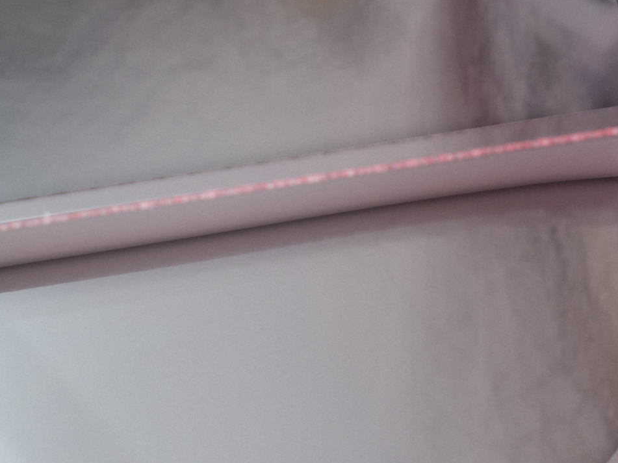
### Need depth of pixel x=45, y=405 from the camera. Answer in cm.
117.7 cm

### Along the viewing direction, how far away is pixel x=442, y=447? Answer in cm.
115.2 cm

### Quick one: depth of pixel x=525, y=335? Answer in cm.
118.5 cm

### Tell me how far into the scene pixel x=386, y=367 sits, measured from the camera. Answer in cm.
117.8 cm

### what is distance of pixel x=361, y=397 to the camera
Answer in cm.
116.9 cm

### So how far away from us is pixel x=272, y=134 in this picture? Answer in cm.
126.1 cm

